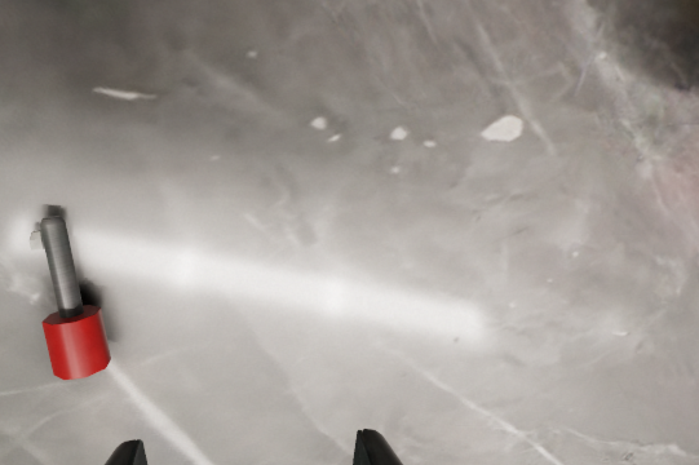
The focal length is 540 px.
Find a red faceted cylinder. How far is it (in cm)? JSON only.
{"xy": [69, 349], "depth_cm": 17.8}
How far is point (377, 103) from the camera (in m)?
0.18
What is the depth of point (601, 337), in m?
0.22
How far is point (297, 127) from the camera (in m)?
0.18
